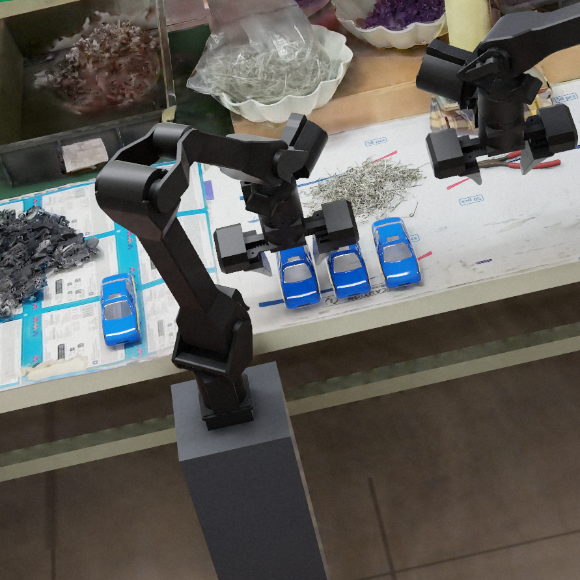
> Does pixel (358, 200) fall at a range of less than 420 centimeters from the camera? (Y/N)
Y
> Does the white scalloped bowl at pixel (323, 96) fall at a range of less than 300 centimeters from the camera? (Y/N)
Y
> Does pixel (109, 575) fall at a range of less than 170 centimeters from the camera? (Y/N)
N
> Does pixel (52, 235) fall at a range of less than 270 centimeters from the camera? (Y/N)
Y
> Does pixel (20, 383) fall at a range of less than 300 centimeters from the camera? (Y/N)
Y
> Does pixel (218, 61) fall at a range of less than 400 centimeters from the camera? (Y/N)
Y
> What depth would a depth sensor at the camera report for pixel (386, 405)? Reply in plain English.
I'd estimate 279 centimeters.
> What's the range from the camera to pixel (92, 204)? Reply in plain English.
Approximately 221 centimeters.
